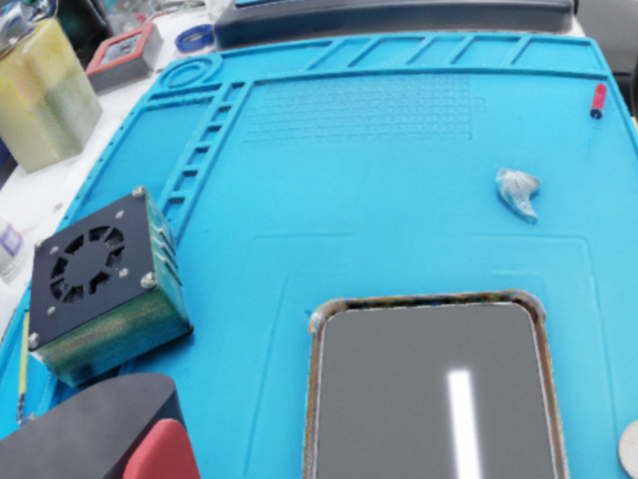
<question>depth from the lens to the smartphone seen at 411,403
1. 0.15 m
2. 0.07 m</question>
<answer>1</answer>
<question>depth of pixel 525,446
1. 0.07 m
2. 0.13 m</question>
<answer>2</answer>
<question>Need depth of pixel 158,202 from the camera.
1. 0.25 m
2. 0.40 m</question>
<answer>1</answer>
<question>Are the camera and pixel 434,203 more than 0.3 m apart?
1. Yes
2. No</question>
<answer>2</answer>
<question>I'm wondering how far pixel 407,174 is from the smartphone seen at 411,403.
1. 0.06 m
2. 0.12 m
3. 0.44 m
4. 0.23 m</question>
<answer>2</answer>
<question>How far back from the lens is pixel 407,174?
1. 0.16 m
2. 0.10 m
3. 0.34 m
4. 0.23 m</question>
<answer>4</answer>
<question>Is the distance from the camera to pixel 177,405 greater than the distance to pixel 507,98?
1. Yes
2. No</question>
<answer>2</answer>
